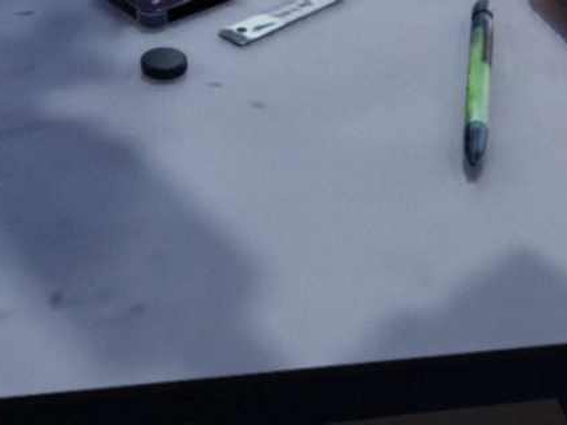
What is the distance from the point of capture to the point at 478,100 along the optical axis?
356 mm

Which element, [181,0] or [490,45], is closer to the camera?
[490,45]

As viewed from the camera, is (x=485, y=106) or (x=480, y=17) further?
(x=480, y=17)

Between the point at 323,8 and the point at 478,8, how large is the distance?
0.292ft

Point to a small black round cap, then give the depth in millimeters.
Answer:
(162, 61), 383 millimeters

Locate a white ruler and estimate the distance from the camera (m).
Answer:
(282, 15), 0.436 m

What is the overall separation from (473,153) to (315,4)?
165 mm

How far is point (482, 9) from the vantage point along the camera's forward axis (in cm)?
42.8

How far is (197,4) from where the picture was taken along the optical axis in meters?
0.433

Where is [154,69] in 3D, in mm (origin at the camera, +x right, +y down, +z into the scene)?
(-64, -71, 379)

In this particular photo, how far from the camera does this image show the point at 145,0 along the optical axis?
0.426 m

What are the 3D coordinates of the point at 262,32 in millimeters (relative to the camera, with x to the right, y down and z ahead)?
(-12, -99, 420)

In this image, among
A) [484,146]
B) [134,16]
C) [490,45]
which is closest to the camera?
[484,146]

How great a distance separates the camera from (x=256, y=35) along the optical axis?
41.8 cm

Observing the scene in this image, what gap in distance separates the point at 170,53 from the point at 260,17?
0.227 feet

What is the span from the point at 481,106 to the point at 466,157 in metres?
0.032

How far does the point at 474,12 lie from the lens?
431mm

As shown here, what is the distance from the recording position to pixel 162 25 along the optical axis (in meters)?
0.423

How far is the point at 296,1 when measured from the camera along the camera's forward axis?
450 millimetres
